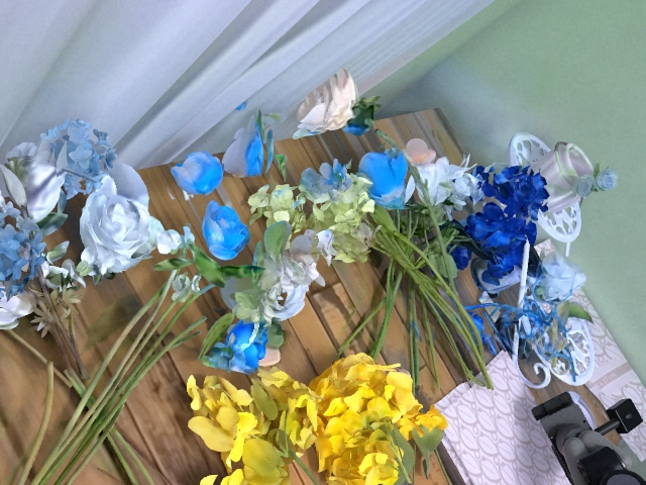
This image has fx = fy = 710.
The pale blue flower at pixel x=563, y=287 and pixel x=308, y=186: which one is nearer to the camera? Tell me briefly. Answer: pixel x=308, y=186
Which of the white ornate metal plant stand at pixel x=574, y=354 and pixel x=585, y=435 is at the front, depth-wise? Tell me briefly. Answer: Pixel x=585, y=435.
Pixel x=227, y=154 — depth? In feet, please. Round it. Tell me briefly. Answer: That's 3 ft.
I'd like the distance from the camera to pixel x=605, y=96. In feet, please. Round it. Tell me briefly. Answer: Looks like 4 ft.
